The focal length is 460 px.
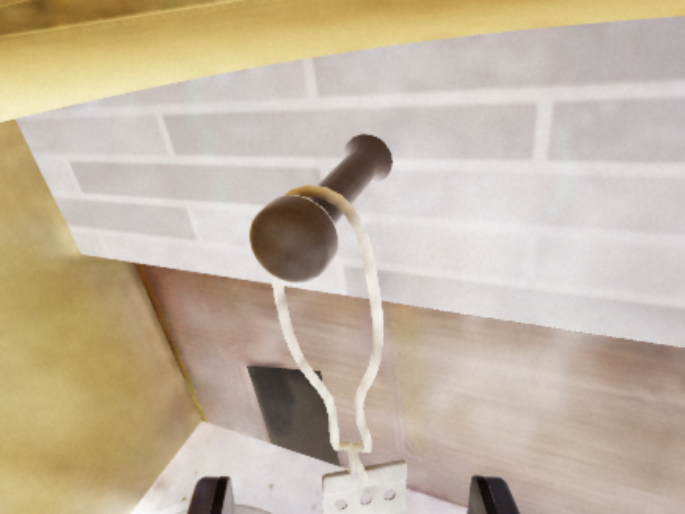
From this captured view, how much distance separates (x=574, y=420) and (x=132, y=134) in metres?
0.190

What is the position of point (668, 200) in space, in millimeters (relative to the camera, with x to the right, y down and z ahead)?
(70, -12, 100)

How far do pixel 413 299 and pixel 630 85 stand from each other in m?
0.078

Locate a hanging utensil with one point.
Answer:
(358, 511)

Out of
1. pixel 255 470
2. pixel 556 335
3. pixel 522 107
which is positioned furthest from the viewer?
pixel 255 470

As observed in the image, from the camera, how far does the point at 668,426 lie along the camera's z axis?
0.162 metres

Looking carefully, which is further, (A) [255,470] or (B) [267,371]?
(A) [255,470]

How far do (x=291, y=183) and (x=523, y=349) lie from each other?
103 mm

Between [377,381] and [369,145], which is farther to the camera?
[377,381]

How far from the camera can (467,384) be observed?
0.616 ft

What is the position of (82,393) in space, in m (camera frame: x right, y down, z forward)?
(-0.124, 0.065, 0.213)

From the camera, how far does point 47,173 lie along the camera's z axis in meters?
0.180

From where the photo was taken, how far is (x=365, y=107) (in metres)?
0.114

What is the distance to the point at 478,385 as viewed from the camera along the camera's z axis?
0.186m

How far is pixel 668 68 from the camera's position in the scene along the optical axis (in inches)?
3.45

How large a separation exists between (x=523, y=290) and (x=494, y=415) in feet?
0.286

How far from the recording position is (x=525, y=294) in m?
0.126

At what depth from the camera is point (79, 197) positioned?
18.1 centimetres
